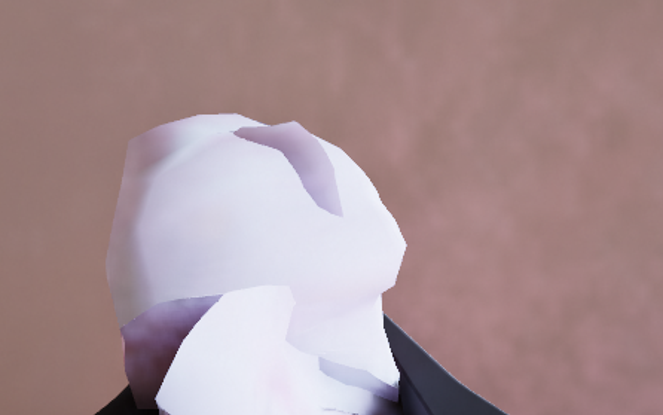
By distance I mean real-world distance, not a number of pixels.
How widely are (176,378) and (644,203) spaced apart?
133 millimetres

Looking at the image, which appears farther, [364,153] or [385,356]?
[364,153]

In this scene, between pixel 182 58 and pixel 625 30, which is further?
pixel 182 58

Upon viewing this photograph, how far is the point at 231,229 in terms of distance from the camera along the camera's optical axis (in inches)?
2.95

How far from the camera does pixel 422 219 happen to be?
16.2 centimetres

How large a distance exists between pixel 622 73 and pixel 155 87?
0.135 metres

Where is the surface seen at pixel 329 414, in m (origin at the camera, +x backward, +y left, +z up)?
(-0.075, 0.000, -0.027)

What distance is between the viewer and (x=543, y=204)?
0.514ft

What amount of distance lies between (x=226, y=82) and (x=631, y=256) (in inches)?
4.85

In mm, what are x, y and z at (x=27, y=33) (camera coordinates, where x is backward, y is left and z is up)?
(-203, 107, 60)

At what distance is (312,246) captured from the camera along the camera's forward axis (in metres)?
0.075

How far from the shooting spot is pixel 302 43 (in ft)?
0.591

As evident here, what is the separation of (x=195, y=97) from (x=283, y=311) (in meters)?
0.128

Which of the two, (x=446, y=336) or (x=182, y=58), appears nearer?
(x=446, y=336)

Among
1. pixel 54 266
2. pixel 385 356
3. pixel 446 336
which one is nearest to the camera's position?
pixel 385 356

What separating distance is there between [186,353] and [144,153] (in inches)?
1.39

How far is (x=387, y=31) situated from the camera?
0.175 m

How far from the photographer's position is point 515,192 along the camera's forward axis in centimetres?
15.9

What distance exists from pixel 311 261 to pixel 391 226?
0.058ft

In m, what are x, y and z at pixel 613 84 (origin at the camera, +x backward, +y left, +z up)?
(-0.159, -0.072, 0.031)

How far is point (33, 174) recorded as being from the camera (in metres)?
0.192

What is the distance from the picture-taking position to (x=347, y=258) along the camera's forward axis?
0.077m

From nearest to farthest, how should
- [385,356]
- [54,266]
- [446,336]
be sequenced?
[385,356], [446,336], [54,266]
